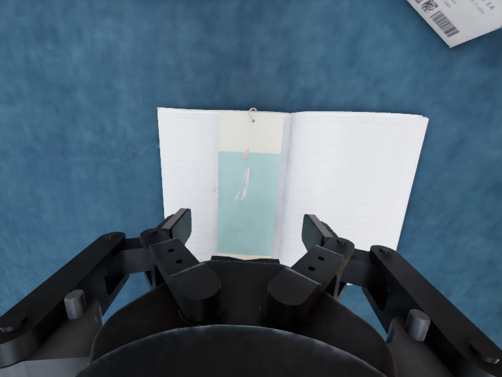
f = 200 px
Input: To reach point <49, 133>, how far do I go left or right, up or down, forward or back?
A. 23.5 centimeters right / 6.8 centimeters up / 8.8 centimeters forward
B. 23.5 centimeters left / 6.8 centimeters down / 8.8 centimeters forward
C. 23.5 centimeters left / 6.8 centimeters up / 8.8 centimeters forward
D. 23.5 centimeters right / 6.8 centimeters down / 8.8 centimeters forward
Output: C. 23.5 centimeters left / 6.8 centimeters up / 8.8 centimeters forward
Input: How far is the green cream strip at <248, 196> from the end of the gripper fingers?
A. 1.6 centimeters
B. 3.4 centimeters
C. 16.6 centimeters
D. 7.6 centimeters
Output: D. 7.6 centimeters
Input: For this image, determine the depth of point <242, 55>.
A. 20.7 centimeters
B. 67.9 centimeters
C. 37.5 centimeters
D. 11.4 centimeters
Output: A. 20.7 centimeters
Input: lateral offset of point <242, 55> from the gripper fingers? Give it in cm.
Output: 0.7 centimeters left.
